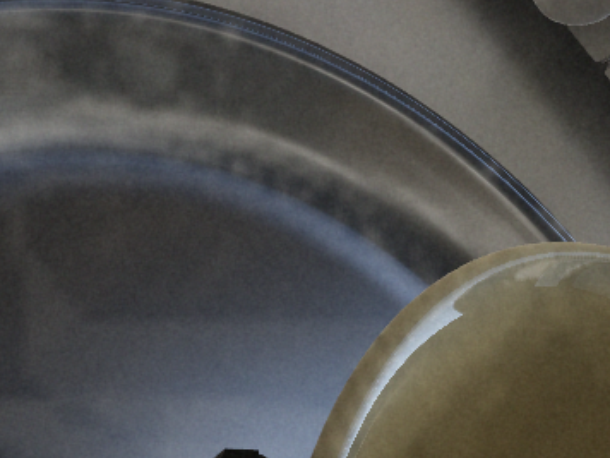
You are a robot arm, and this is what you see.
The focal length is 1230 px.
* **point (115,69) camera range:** 20.5 centimeters
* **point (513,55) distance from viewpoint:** 30.5 centimeters
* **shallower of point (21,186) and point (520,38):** Point (21,186)
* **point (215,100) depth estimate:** 21.9 centimeters
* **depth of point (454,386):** 16.3 centimeters
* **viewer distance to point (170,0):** 20.5 centimeters
